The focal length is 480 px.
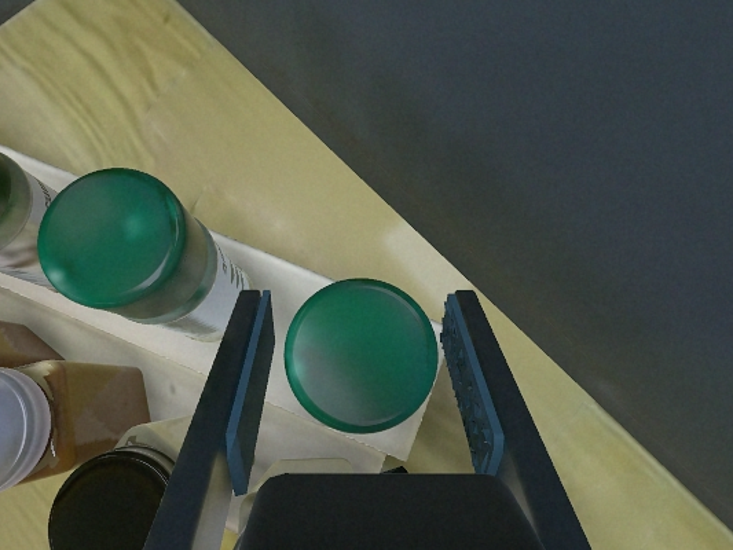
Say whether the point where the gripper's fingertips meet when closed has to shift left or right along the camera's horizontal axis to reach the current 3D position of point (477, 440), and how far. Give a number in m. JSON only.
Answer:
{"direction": "right", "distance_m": 0.028}

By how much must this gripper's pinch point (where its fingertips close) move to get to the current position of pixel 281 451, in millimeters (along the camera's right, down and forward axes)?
(-43, 82, 108)

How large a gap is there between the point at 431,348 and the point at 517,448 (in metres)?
0.027

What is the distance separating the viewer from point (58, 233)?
10.9 cm

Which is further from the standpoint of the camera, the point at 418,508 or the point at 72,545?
the point at 72,545

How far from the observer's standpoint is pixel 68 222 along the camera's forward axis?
11.0 cm

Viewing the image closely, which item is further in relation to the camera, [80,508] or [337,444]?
[337,444]

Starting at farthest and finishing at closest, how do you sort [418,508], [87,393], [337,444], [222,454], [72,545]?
[337,444]
[87,393]
[72,545]
[222,454]
[418,508]

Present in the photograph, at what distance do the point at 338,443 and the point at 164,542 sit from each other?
0.187 meters

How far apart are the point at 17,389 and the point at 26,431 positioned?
0.014 meters

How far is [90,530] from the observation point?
14.7cm

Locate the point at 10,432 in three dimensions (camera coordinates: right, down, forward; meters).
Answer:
(-0.119, 0.052, 0.154)

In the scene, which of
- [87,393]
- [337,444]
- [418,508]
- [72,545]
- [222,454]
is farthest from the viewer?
[337,444]

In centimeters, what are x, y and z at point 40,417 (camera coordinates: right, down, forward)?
(-11.4, 5.0, 16.2)

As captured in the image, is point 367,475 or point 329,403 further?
point 329,403

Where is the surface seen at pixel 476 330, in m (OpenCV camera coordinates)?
(0.028, 0.014, 0.126)

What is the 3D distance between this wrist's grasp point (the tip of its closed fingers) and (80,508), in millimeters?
108

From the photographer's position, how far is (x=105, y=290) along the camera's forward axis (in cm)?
10.7

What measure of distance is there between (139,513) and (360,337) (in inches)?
4.06

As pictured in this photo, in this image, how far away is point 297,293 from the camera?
21.0 cm

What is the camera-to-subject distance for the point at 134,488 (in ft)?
0.494

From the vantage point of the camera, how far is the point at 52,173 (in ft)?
0.711

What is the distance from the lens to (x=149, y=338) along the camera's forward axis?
20.2cm

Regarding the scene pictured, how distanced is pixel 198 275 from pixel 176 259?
0.018 meters

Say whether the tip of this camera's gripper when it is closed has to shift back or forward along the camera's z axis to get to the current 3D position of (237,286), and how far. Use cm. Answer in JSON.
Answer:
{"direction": "forward", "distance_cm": 2.4}

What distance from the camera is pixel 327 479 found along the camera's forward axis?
0.043 meters

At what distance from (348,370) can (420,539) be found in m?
0.071
